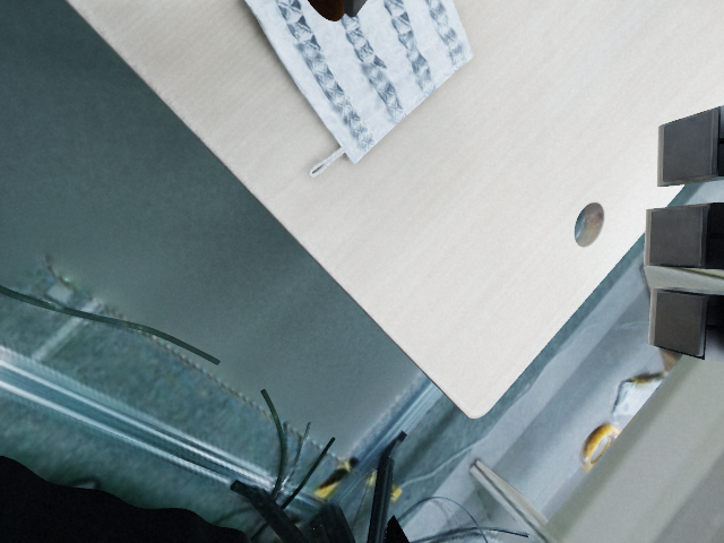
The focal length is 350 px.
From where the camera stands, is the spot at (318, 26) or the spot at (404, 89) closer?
The spot at (318, 26).
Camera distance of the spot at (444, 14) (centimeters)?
26 centimeters.
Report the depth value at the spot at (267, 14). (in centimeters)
21 centimeters.
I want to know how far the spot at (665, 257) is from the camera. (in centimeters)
17 centimeters.
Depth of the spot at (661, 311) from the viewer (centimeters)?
17 centimeters.
